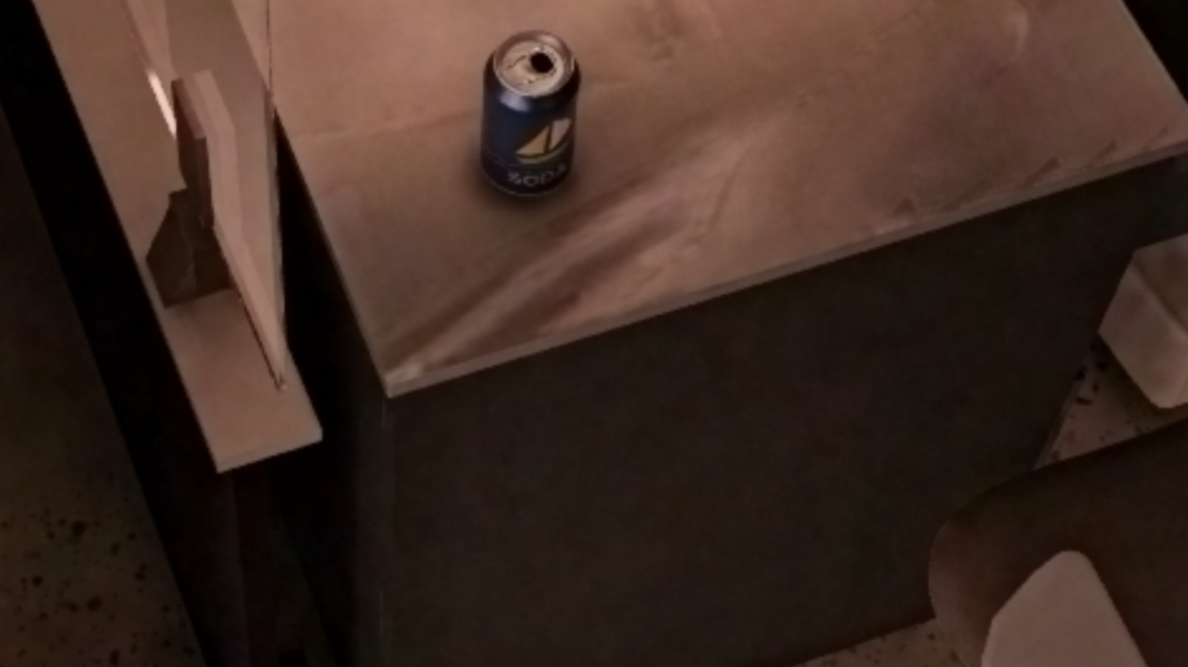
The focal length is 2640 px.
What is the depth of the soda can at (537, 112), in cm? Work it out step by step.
Physical size: about 6.3 cm
Edges: (483, 110), (576, 115)
Size in pixels = sqrt((576 - 483)^2 + (115 - 110)^2) = 93 px
Depth = focal length * physical size / size in pixels = 2640 * 6.3 / 93 = 178.8 cm
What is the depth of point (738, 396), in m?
1.988
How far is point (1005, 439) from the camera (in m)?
2.240
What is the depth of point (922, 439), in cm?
217.8
